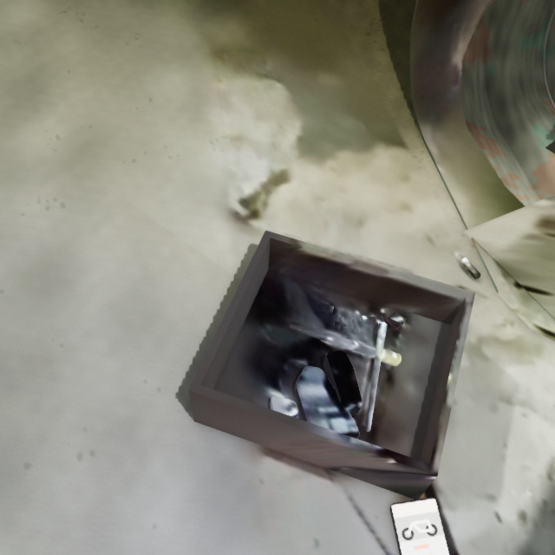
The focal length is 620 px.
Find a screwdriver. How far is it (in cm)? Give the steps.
Pixel: (342, 341)
Endpoints: (289, 325), (375, 352)
Apparent size = √((375 − 289)² + (352 − 325)²) = 90 px
Real size ≈ 13.8 cm
Depth = focal length × real size ÷ apparent size = 620 × 13.8 ÷ 90 = 95.1 cm
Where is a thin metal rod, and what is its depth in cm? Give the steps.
Pixel: (369, 416)
Endpoints: (366, 430), (383, 322)
Apparent size = √((383 − 366)² + (430 − 322)²) = 109 px
Real size ≈ 16.8 cm
Depth = focal length × real size ÷ apparent size = 620 × 16.8 ÷ 109 = 95.6 cm
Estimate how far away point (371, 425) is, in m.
0.89
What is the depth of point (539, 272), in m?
1.01
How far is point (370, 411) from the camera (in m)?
0.89
